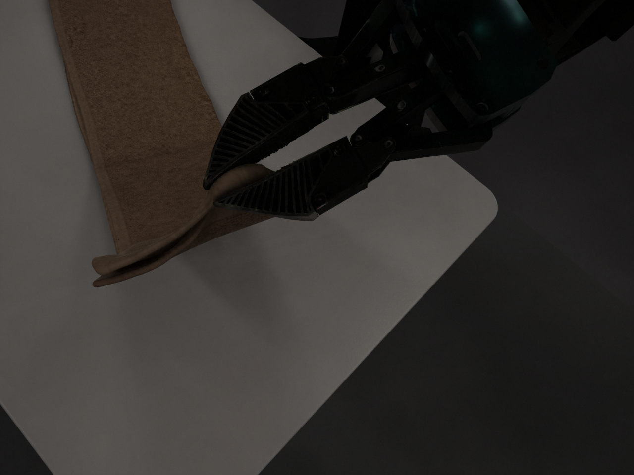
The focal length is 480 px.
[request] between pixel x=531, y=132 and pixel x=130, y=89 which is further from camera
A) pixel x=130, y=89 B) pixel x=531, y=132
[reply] B) pixel x=531, y=132
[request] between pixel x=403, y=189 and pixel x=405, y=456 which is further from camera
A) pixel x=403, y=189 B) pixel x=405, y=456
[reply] B) pixel x=405, y=456
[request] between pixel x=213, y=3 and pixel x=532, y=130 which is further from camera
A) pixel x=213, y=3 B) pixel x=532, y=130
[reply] B) pixel x=532, y=130
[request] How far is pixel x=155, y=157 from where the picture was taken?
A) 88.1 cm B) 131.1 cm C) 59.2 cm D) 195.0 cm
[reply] C) 59.2 cm
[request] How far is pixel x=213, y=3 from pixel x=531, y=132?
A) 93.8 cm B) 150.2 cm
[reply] B) 150.2 cm
